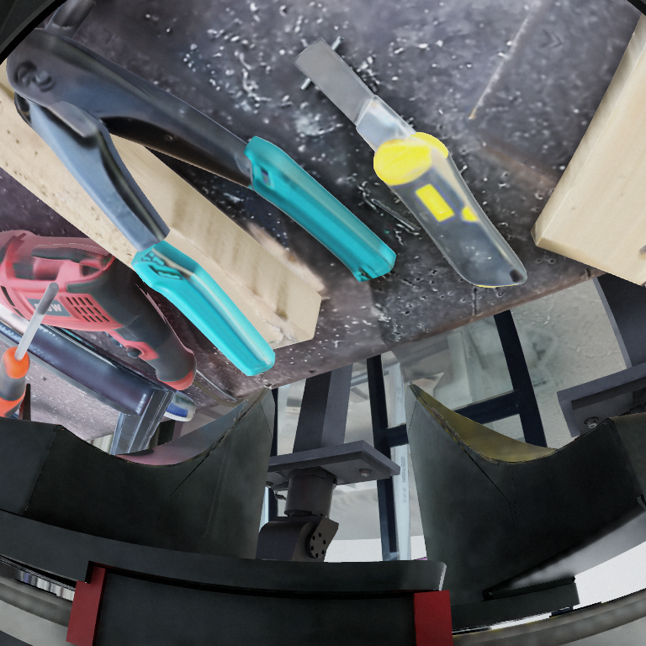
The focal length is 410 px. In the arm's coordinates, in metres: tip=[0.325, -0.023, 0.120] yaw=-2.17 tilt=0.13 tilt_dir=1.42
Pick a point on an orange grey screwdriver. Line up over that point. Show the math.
Orange grey screwdriver: at (6, 390)
Going straight down, the gripper lands at: (364, 180)
Gap right in the picture ~ -0.216 m
Gap up in the picture ~ -0.053 m
Picture right, in the arm's axes = (cos(yaw), sin(yaw)) = (cos(-2.17), sin(-2.17)) = (-0.564, -0.826)
Picture up, in the arm's axes = (-sin(yaw), cos(yaw)) = (0.826, -0.564)
Move = gap right * picture right + gap up * picture up = -0.216 * (-0.564, -0.826) + (-0.053) * (0.826, -0.564) = (0.078, 0.208) m
Target = tip + move = (0.325, -0.023) + (0.078, 0.208) = (0.403, 0.185) m
Length of the move = sqrt(0.078**2 + 0.208**2) = 0.222 m
Lined up before the move (within 0.02 m)? 0.222 >= 0.02, so no
